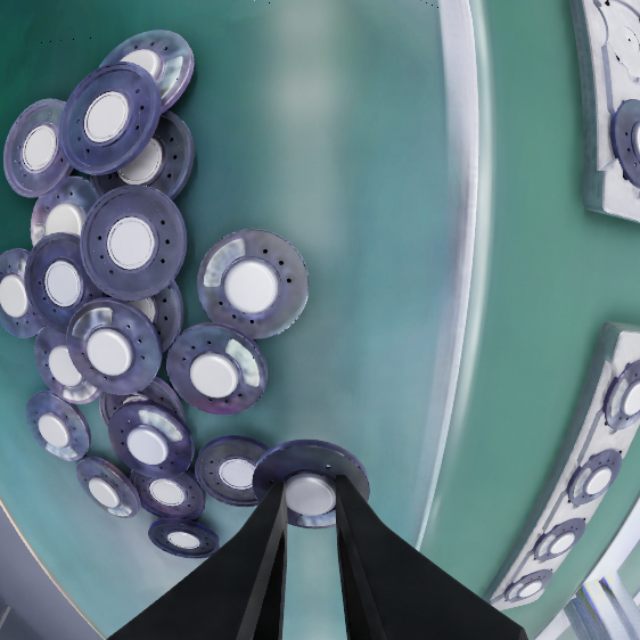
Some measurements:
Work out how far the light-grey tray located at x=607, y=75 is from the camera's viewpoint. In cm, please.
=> ~7.8 centimetres.
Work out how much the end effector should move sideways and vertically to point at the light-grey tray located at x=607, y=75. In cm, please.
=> Right by 11.1 centimetres and up by 14.8 centimetres.
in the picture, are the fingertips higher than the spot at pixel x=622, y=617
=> Yes.
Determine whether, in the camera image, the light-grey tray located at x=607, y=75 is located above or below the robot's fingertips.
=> Above.
